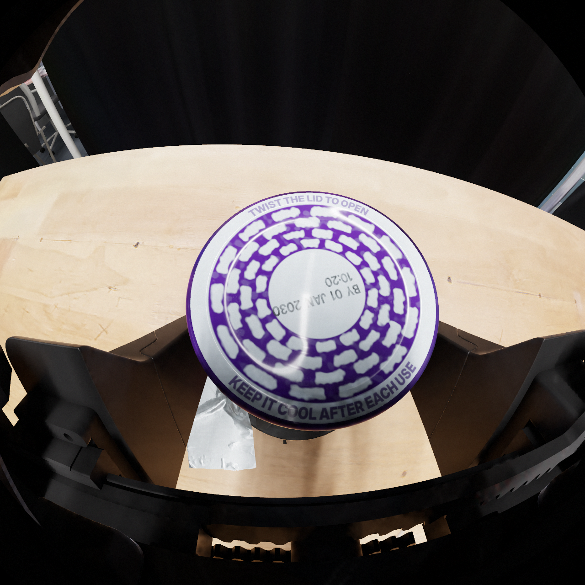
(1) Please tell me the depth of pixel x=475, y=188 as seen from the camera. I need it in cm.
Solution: 27.8
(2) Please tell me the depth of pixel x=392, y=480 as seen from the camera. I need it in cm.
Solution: 15.9
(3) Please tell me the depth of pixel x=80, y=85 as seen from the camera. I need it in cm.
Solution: 35.6
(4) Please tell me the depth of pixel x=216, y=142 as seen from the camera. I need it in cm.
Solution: 56.6
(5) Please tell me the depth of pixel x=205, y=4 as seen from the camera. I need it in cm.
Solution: 25.7
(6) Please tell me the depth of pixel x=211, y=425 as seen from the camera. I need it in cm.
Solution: 17.3
